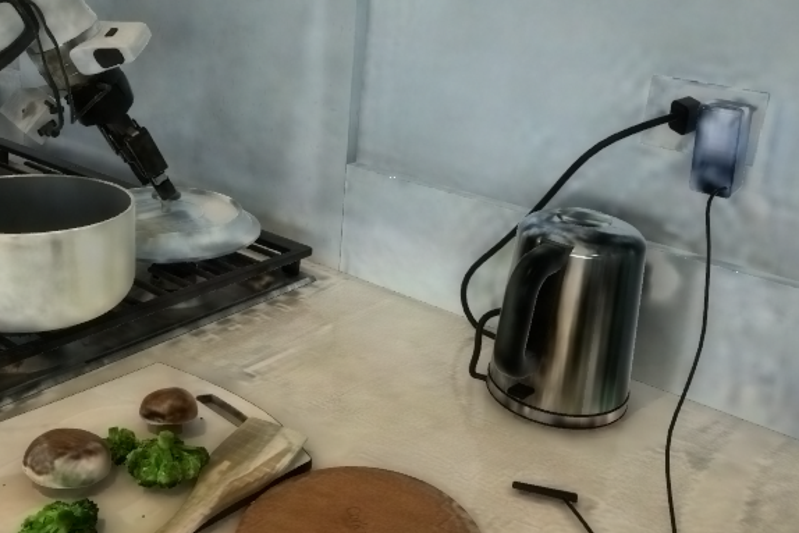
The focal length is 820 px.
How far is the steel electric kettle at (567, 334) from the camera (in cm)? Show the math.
True size ≈ 20.0 cm
Endpoints: (551, 414), (594, 210)
Apparent size = sqrt((594 - 551)^2 + (414 - 210)^2) = 208 px
Distance = focal length * true size / apparent size = 820 * 20.0 / 208 = 78.8 cm
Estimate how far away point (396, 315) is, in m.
1.002
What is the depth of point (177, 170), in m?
1.279
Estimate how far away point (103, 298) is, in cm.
79.7
